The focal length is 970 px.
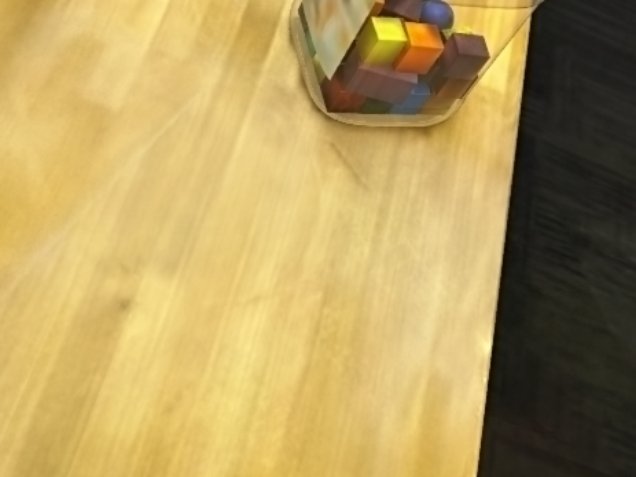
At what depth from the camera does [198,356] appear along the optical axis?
56.5 cm

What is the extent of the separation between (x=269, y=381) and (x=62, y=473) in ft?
0.432

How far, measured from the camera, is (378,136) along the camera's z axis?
701 mm

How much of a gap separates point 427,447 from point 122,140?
0.882ft

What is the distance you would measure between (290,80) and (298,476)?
0.943ft

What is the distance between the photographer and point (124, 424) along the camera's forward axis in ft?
1.735

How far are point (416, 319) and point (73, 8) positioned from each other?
31.6cm

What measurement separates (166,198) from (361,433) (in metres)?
0.187

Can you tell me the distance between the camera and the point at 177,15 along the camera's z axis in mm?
691

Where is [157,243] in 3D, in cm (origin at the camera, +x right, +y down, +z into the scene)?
(-9.9, 0.3, 59.1)

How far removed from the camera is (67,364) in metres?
0.533

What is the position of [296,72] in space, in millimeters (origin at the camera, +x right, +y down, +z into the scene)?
(-16, -121, 704)

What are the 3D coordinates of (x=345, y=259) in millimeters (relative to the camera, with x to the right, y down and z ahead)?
(17, 13, 637)

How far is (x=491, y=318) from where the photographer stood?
0.655m

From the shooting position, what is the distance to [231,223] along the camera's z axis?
619 millimetres

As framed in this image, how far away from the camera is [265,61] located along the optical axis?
699 millimetres

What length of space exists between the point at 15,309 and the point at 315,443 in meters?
0.187

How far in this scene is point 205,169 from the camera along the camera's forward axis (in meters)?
0.632
